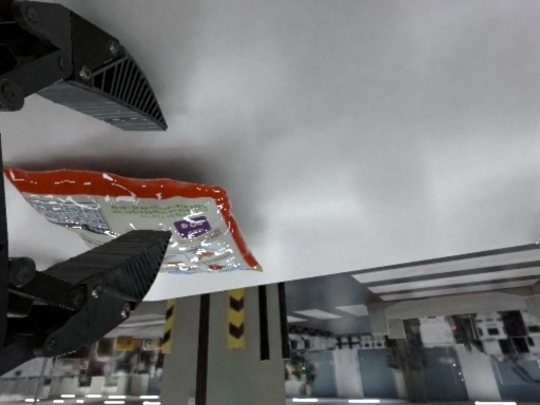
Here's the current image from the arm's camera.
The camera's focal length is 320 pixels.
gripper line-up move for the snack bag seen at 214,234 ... 0.018 m right, 0.046 m down
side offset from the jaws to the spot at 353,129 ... 0.125 m right
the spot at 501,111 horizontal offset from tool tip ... 0.218 m right
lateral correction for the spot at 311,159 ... Right
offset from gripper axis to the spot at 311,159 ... 0.098 m right, 0.016 m up
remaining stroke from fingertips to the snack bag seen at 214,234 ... 0.070 m
